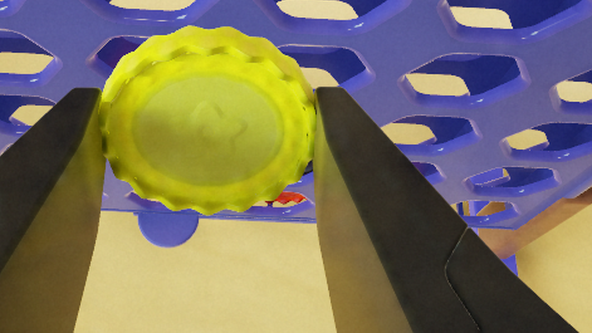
The yellow disc at column 225, row 126 is how far from the camera? (in cm) Format: JSON
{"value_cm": 10.6}
Grasp planning: width of the yellow disc at column 225, row 126? (in cm) Format: JSON
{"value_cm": 3.1}
